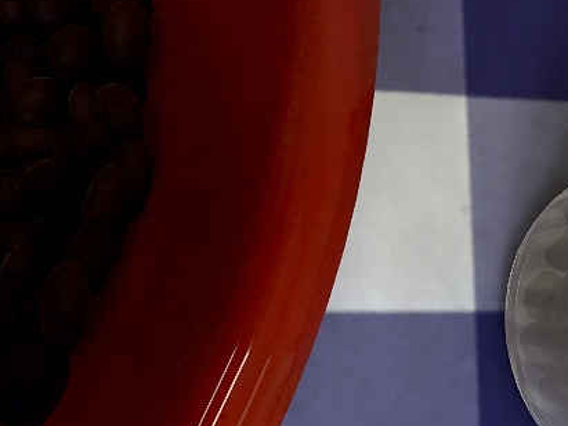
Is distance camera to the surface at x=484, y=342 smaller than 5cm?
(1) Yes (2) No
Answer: (2) No
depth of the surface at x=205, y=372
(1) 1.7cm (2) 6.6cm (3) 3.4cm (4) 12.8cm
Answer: (3) 3.4cm
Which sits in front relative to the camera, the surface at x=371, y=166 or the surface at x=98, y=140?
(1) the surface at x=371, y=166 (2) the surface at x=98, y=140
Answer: (2) the surface at x=98, y=140
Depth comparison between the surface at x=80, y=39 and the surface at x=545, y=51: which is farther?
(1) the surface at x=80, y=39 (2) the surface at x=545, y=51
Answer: (2) the surface at x=545, y=51
